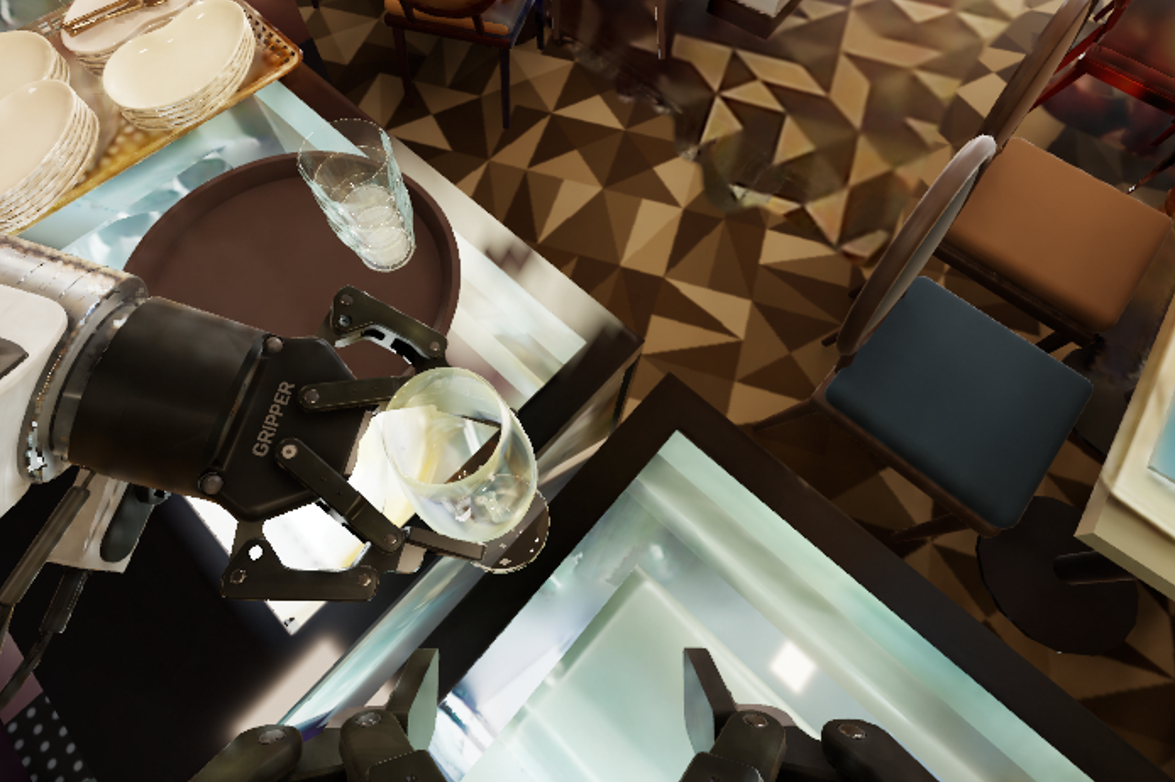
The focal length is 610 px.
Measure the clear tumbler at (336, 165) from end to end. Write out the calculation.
Actual span ≈ 8.3 cm
Endpoints: (297, 165), (395, 165)
Span in pixels = 395 - 297 = 98 px
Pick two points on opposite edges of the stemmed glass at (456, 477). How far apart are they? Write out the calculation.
Actual span ≈ 5.4 cm
Endpoints: (410, 501), (529, 441)
Span in pixels = √((529 - 410)² + (501 - 441)²) = 133 px
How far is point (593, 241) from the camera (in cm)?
213.3
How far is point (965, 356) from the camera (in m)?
1.41
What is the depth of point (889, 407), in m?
1.35
